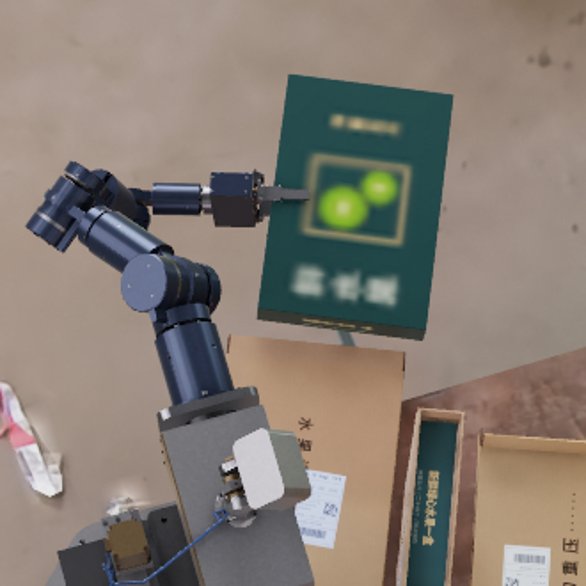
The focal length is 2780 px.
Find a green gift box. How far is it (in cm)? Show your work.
Location: (395, 158)
Opposite edges: (340, 330), (371, 83)
Size in pixels = √((371 - 340)² + (330 - 83)²) = 249 px
Physical size ≈ 45.3 cm
Distance from the camera = focal length × physical size / size in pixels = 2780 × 45.3 / 249 = 505.8 cm
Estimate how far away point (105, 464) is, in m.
5.66
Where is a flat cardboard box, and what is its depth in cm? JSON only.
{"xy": [544, 514], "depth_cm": 462.5}
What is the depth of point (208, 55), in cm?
585.7
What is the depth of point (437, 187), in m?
4.87
